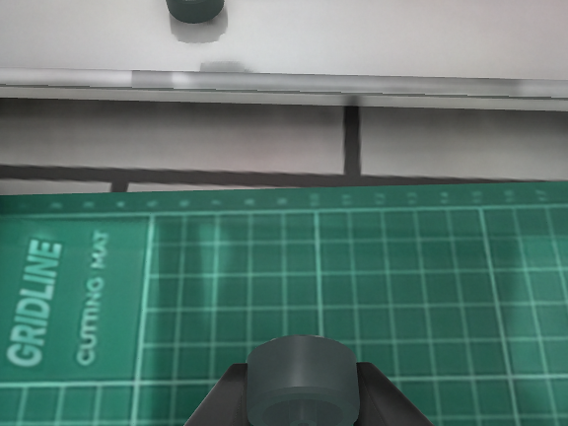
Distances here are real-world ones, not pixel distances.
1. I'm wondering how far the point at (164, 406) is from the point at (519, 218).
~4.6 in
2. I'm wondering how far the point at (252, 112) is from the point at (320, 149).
~1.1 in
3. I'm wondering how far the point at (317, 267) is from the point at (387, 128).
~2.2 in
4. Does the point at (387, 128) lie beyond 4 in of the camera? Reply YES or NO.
YES
